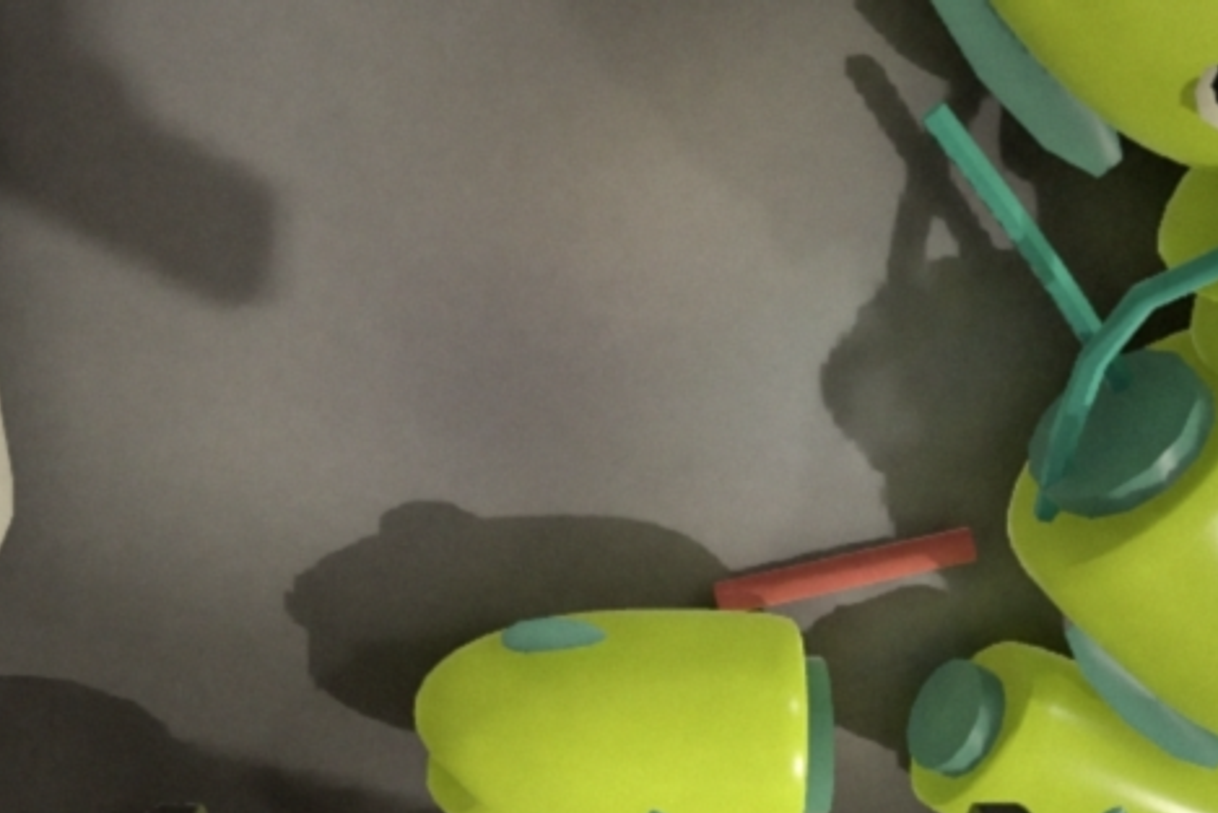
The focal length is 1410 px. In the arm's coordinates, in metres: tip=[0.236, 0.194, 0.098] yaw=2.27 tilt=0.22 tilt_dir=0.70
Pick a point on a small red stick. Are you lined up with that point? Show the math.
Small red stick: pixel (915, 562)
Going straight down, the gripper lands at: (575, 479)
Gap right in the picture ≈ 0.059 m
Gap up in the picture ≈ -0.014 m
Picture right, in the arm's axes = (cos(yaw), sin(yaw)) = (cos(2.27), sin(2.27)) = (-0.644, 0.765)
Picture up, in the arm's axes = (-sin(yaw), cos(yaw)) = (-0.765, -0.644)
Move = gap right * picture right + gap up * picture up = 0.059 * (-0.644, 0.765) + (-0.014) * (-0.765, -0.644) = (-0.027, 0.054) m
Goal = tip + move = (0.236, 0.194) + (-0.027, 0.054) = (0.209, 0.248) m
Length of the move = sqrt((-0.027)^2 + 0.054^2) = 0.060 m
Lined up (within 0.02 m)? 0.060 >= 0.02, so no
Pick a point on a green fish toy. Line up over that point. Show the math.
Green fish toy: pixel (650, 741)
Going straight down, the gripper lands at: (575, 479)
Gap right in the picture ≈ 0.012 m
Gap up in the picture ≈ -0.027 m
Picture right, in the arm's axes = (cos(yaw), sin(yaw)) = (cos(2.27), sin(2.27)) = (-0.644, 0.765)
Picture up, in the arm's axes = (-sin(yaw), cos(yaw)) = (-0.765, -0.644)
Move = gap right * picture right + gap up * picture up = 0.012 * (-0.644, 0.765) + (-0.027) * (-0.765, -0.644) = (0.013, 0.027) m
Goal = tip + move = (0.236, 0.194) + (0.013, 0.027) = (0.249, 0.221) m
Length of the move = sqrt(0.013^2 + 0.027^2) = 0.030 m
Lined up already (within 0.02 m)? 0.030 >= 0.02, so no
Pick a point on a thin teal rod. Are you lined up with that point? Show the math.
Thin teal rod: pixel (1027, 237)
Going straight down, the gripper lands at: (575, 479)
Gap right in the picture ≈ 0.063 m
Gap up in the picture ≈ 0.049 m
Picture right, in the arm's axes = (cos(yaw), sin(yaw)) = (cos(2.27), sin(2.27)) = (-0.644, 0.765)
Picture up, in the arm's axes = (-sin(yaw), cos(yaw)) = (-0.765, -0.644)
Move = gap right * picture right + gap up * picture up = 0.063 * (-0.644, 0.765) + 0.049 * (-0.765, -0.644) = (-0.078, 0.017) m
Goal = tip + move = (0.236, 0.194) + (-0.078, 0.017) = (0.158, 0.211) m
Length of the move = sqrt((-0.078)^2 + 0.017^2) = 0.080 m
Lined up (within 0.02 m)? 0.080 >= 0.02, so no
